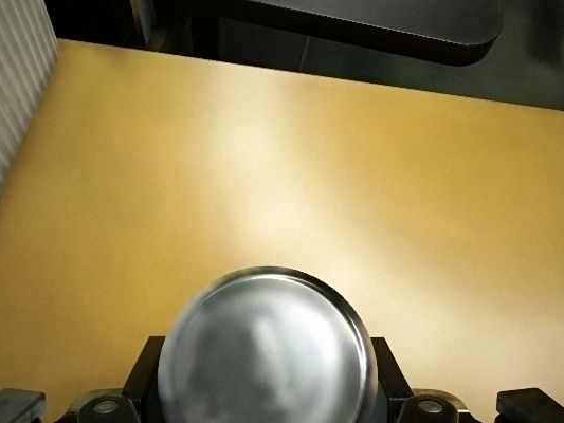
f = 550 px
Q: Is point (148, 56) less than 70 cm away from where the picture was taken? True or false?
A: true
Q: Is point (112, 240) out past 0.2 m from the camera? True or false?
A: true
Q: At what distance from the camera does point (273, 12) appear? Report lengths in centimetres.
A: 29 cm
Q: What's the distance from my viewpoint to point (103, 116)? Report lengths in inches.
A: 11 in
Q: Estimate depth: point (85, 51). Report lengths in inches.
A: 11 in
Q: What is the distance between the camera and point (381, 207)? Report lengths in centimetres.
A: 26 cm
